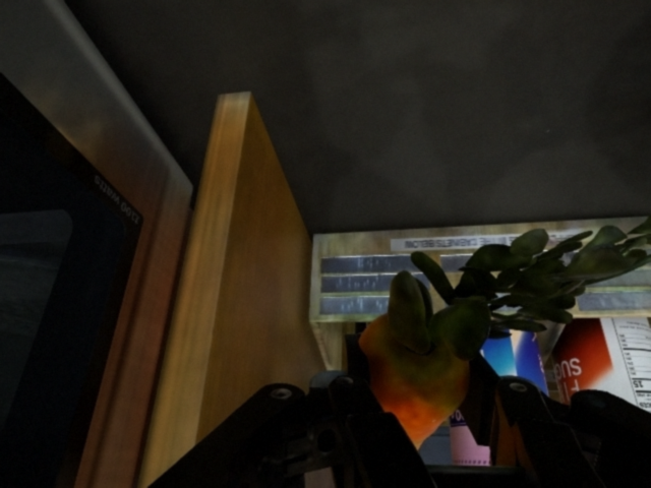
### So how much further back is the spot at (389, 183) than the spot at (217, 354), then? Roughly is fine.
0.13 meters.

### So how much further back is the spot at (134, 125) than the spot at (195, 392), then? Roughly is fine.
0.06 meters.

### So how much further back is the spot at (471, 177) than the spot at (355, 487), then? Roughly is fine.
0.20 meters.

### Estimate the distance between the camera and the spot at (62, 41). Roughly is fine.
0.17 meters.

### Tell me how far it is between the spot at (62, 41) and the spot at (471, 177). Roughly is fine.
0.25 meters.

